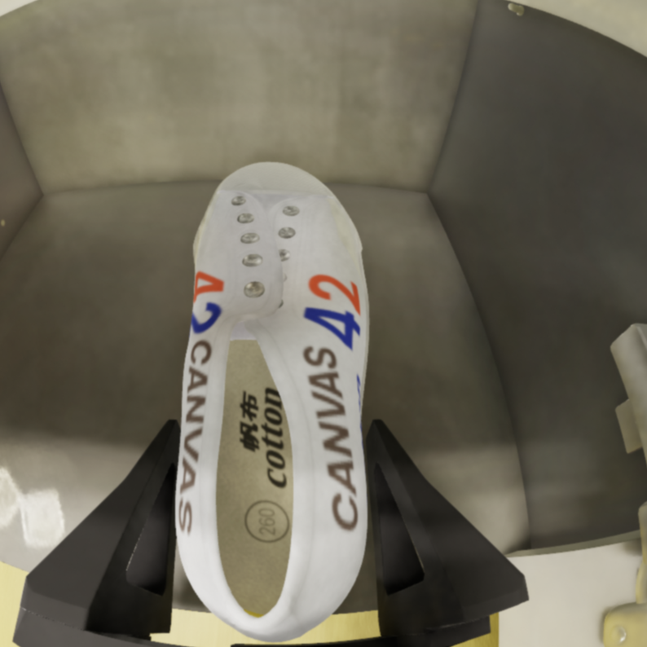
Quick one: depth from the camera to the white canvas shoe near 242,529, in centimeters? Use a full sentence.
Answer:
The camera sees the white canvas shoe near 242,529 at a depth of 11.6 cm.
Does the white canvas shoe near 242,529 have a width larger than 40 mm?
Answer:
Yes.
